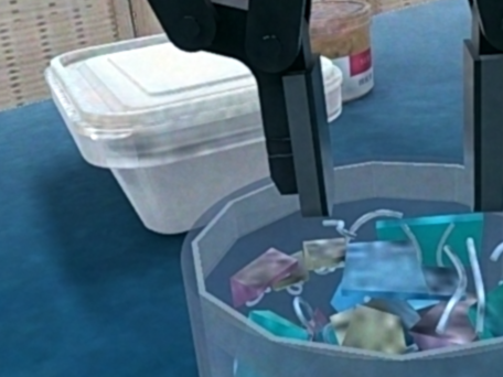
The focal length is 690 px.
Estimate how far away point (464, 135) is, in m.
0.170
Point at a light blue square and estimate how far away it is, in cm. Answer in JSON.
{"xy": [363, 269], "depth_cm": 17.1}
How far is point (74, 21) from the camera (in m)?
1.113
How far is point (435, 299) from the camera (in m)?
0.180
